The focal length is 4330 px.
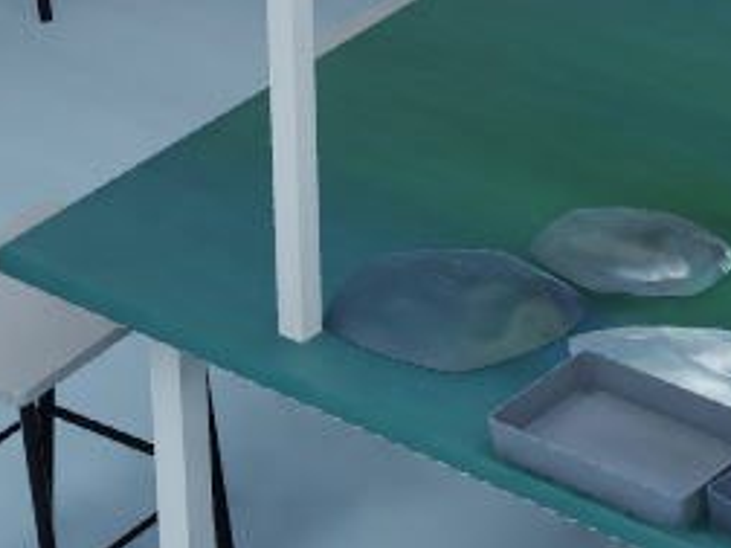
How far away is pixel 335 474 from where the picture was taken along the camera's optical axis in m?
5.217

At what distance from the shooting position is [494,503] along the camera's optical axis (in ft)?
16.920

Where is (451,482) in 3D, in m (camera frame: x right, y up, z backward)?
(0.103, -0.251, -5.196)

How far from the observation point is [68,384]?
540.1 centimetres

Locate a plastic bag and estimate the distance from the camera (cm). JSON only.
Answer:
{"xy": [477, 302], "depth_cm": 410.1}

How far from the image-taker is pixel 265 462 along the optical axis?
17.196ft

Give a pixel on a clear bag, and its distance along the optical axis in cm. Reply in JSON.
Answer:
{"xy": [584, 259], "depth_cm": 418.9}

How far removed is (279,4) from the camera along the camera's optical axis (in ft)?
12.826

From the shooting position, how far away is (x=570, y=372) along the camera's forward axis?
398.8 centimetres

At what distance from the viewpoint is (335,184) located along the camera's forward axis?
4.345 metres

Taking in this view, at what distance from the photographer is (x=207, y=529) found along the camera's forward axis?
4338 mm

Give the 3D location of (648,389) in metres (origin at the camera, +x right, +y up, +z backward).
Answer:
(0.259, -0.106, -3.964)

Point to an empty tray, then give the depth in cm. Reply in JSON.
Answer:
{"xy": [651, 445], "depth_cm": 392.5}
